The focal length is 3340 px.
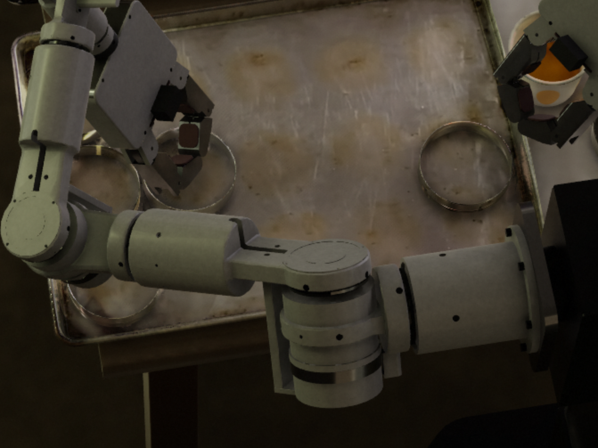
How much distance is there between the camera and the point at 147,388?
4.710 meters

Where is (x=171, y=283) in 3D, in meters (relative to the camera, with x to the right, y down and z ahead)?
(-0.149, 0.070, 3.901)

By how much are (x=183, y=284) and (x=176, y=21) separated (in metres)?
0.692

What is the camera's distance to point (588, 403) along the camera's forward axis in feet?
13.982

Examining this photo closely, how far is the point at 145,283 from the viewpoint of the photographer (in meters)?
3.923

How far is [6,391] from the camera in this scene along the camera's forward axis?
5.262m

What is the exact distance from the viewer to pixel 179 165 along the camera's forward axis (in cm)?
432.6

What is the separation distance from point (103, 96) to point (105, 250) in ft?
0.881

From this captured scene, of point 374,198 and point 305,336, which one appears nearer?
point 305,336

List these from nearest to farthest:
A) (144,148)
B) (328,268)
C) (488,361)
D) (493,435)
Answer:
(328,268), (144,148), (493,435), (488,361)

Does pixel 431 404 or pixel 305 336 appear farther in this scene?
pixel 431 404

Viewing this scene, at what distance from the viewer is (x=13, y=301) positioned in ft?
17.474

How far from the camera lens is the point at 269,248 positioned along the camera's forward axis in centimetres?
387.4

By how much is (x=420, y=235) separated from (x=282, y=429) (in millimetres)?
928

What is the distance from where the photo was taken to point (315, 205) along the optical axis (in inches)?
173.53

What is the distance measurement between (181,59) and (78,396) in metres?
0.937

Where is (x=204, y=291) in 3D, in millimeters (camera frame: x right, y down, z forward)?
(-110, 79, 3893)

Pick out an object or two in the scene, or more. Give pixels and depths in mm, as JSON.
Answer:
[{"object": "ring mold", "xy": [221, 143], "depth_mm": 4415}]
